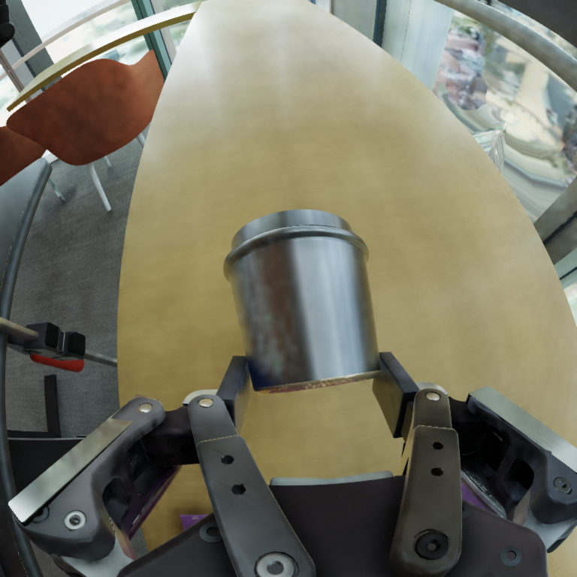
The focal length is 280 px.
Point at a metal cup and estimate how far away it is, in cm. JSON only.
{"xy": [315, 290], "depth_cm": 10.4}
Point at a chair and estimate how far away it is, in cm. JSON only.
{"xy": [107, 123], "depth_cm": 79.6}
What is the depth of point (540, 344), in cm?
18.8
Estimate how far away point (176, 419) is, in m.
0.077
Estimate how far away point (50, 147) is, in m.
0.761
